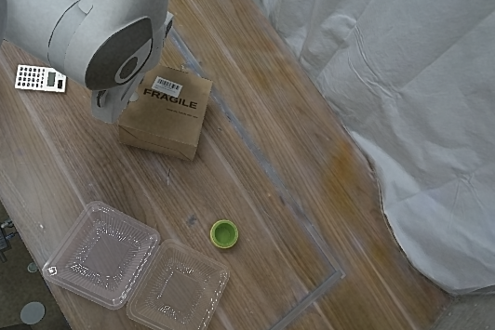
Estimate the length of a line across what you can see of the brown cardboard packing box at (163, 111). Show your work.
True span ≈ 17.3 cm
Edge pixels: (153, 151), (175, 69)
Span in pixels = sqrt((175 - 153)^2 + (151 - 69)^2) = 85 px
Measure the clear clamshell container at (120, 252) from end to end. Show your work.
True span ≈ 28.9 cm
Edge pixels: (65, 236), (215, 306)
Span in pixels = sqrt((215 - 65)^2 + (306 - 236)^2) = 166 px
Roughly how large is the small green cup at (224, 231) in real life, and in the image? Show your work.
True span ≈ 5.2 cm
Edge pixels: (224, 220), (224, 247)
Span in pixels = 247 - 220 = 27 px
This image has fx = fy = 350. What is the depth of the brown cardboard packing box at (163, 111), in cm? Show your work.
Depth = focal length * true span / span in pixels = 350 * 17.3 / 85 = 71.2 cm
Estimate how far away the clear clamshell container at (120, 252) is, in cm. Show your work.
Depth = focal length * true span / span in pixels = 350 * 28.9 / 166 = 60.9 cm
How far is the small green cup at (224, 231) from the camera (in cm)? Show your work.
Depth = focal length * true span / span in pixels = 350 * 5.2 / 27 = 67.4 cm
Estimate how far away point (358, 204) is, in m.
0.85
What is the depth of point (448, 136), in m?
0.71
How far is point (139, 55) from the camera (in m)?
0.42
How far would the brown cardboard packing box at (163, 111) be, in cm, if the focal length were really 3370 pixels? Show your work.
Depth = focal length * true span / span in pixels = 3370 * 17.3 / 85 = 685.9 cm
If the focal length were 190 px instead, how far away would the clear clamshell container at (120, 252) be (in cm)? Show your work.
Depth = focal length * true span / span in pixels = 190 * 28.9 / 166 = 33.1 cm
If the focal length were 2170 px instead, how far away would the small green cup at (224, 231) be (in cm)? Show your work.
Depth = focal length * true span / span in pixels = 2170 * 5.2 / 27 = 417.9 cm
